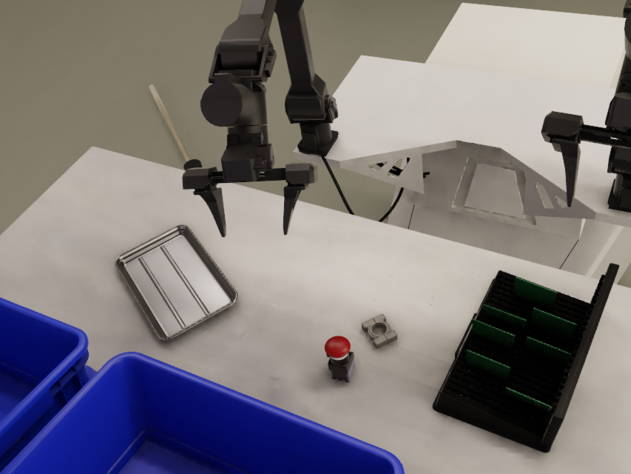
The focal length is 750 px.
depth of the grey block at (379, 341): 1.15 meters
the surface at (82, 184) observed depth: 1.54 meters
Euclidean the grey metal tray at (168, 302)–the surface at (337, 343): 0.35 meters
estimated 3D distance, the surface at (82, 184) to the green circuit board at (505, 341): 0.92 meters
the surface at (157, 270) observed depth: 1.34 meters
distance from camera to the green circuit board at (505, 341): 1.07 meters
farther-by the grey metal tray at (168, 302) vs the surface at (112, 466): 0.26 meters
